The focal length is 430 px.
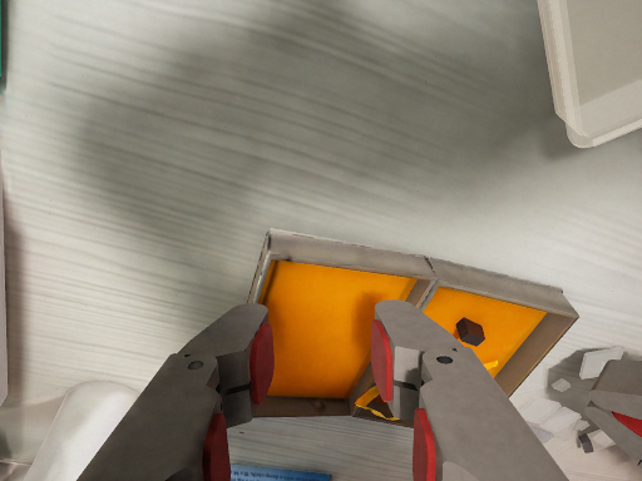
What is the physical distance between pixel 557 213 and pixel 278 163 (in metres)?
0.205

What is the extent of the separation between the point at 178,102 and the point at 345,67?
100 mm

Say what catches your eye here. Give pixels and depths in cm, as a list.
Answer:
- small black block [464,331]: 34.5 cm

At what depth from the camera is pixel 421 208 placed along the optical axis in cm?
30.6

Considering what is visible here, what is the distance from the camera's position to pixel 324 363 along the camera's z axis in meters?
0.374

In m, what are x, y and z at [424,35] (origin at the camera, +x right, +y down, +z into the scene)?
(0.058, -0.115, 0.241)

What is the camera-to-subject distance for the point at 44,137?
26.2 centimetres

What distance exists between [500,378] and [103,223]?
359 millimetres

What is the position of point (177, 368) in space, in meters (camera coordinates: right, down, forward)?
(-0.053, 0.047, 0.158)

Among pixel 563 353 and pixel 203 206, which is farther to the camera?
pixel 563 353

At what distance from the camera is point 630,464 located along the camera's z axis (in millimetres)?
532

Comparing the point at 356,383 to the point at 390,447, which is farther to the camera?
the point at 390,447

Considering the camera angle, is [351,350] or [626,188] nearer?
[626,188]

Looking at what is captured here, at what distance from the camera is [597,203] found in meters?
0.311

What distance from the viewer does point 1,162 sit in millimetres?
270

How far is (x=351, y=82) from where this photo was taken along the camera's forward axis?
9.98 inches

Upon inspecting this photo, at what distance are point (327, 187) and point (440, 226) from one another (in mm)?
90

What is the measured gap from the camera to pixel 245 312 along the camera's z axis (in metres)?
0.205
